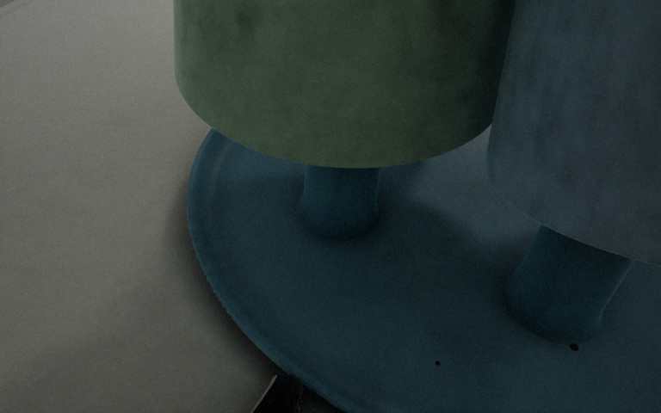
### In terms of depth, which comes first from the camera: the spot at (512, 4) or the spot at (520, 283)?
[A] the spot at (512, 4)
[B] the spot at (520, 283)
A

### Estimate depth: the spot at (550, 132).
[A] 15 centimeters
[B] 4 centimeters
[C] 8 centimeters
C

### Taking the spot at (571, 224) as the closer one, how much farther is the spot at (596, 298)?
[A] 4 centimeters
[B] 8 centimeters
[C] 2 centimeters
[D] 14 centimeters
A

### Estimate the distance from the camera to the spot at (260, 303).
[A] 29 centimeters
[B] 13 centimeters
B

### please estimate depth for the spot at (198, 264)
[A] 15 centimeters
[B] 3 centimeters
[C] 7 centimeters
[D] 31 centimeters
A

### The spot at (596, 298) to the spot at (520, 283), how far?
[A] 2 centimeters
[B] 3 centimeters
A

